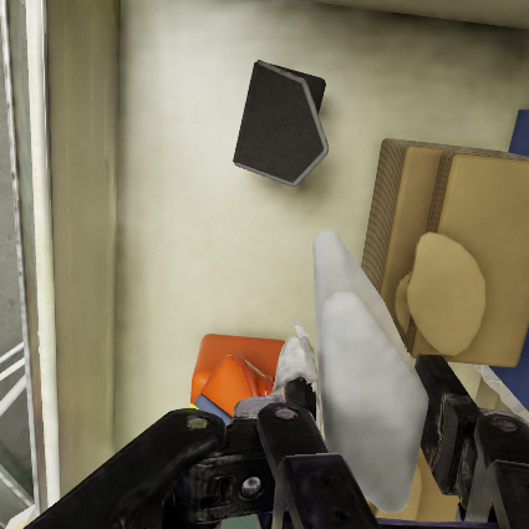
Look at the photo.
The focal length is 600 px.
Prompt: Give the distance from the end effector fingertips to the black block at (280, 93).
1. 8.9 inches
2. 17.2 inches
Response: 1

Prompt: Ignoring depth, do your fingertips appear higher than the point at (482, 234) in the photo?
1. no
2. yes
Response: 1

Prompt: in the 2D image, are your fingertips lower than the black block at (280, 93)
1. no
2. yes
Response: 2

